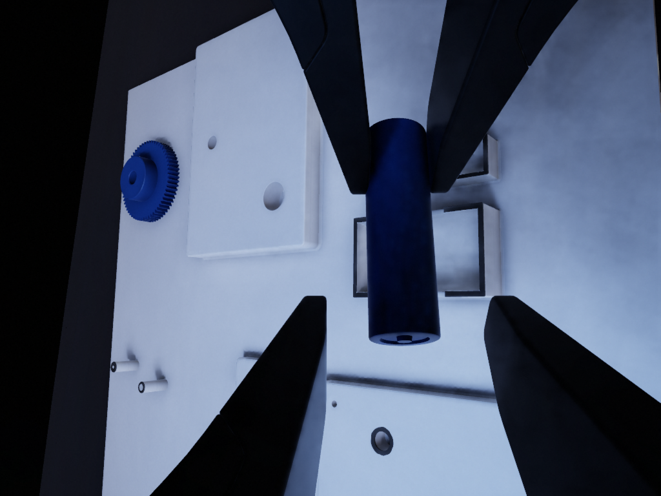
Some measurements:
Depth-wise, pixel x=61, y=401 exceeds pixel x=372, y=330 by 14 inches.
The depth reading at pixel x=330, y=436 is 10 inches.
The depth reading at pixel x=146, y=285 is 16 inches.
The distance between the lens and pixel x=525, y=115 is 9 inches.
